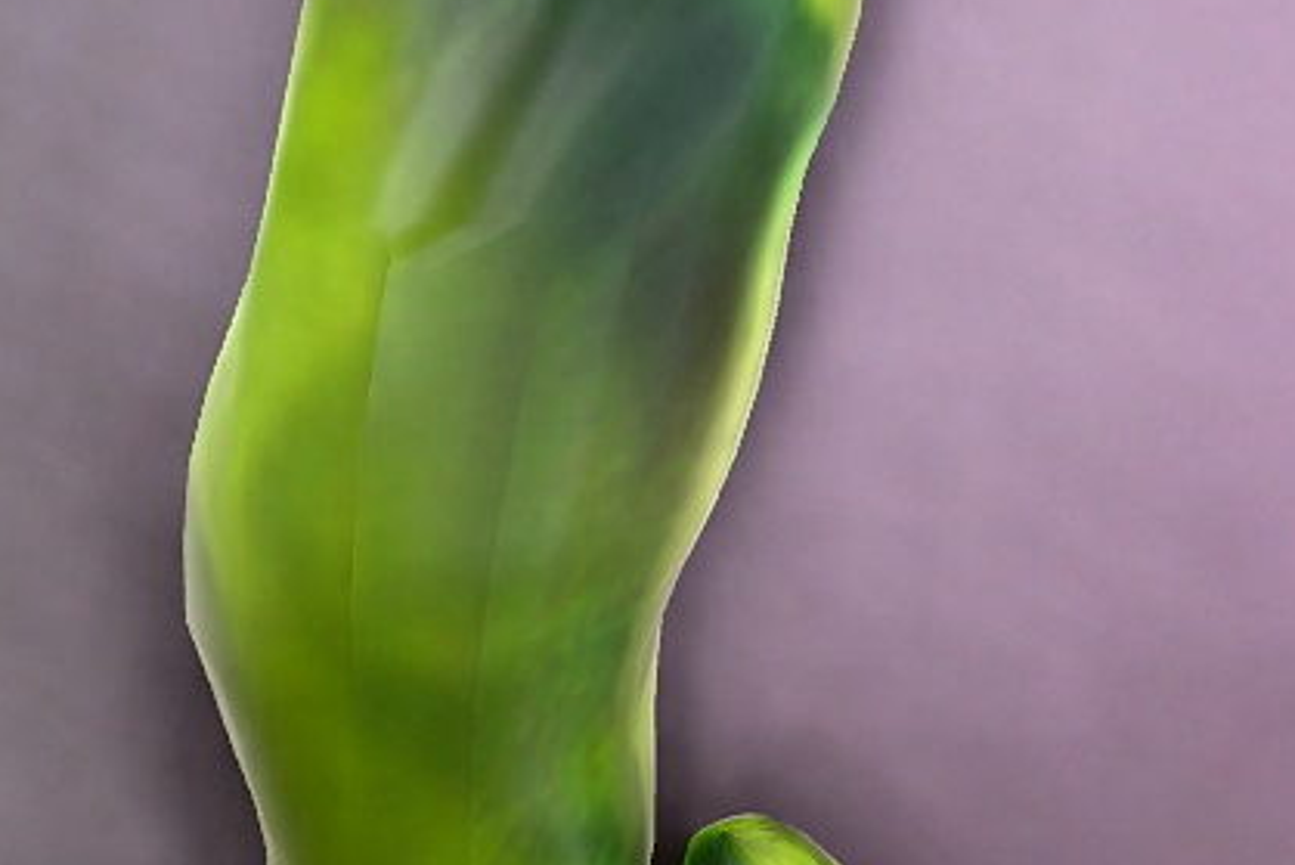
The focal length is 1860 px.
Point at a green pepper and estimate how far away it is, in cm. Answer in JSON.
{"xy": [664, 88], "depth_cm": 9.8}
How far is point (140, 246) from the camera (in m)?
0.138
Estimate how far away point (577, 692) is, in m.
0.120
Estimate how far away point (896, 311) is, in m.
0.131
